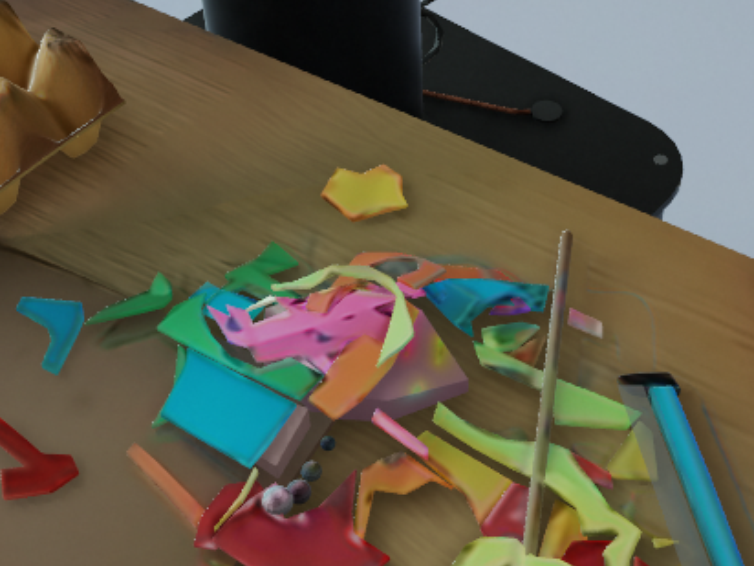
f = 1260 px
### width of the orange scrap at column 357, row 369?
approx. 0.018 m

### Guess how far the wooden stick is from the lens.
approx. 0.518 m

